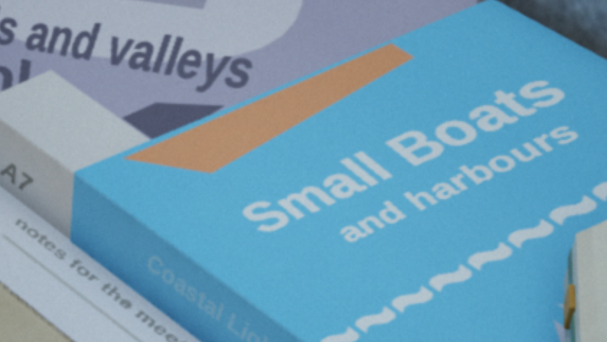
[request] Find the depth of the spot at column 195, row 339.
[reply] 18.5 inches
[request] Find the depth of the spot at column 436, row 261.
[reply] 18.6 inches
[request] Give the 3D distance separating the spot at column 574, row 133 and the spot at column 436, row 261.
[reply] 3.4 inches
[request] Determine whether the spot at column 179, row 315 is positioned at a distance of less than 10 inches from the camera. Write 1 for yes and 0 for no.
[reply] 0
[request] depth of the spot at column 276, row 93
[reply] 21.0 inches
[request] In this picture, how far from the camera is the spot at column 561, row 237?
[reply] 19.2 inches
